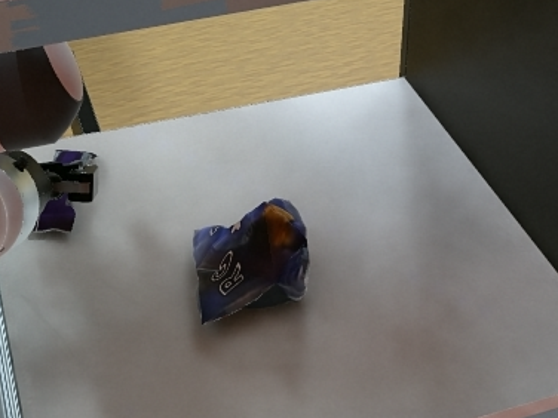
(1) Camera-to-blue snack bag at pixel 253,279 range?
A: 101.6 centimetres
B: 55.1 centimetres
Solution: A: 101.6 centimetres
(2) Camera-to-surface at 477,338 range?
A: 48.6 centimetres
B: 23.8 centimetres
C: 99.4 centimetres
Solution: C: 99.4 centimetres
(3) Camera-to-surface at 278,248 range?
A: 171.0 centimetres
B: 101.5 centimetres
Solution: B: 101.5 centimetres
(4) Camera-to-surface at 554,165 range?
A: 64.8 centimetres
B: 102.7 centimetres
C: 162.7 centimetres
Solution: B: 102.7 centimetres
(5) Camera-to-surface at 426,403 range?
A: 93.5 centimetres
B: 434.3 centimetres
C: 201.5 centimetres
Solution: A: 93.5 centimetres
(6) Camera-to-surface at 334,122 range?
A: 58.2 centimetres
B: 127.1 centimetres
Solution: B: 127.1 centimetres
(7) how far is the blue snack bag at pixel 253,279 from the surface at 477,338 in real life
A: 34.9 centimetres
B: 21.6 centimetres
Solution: B: 21.6 centimetres
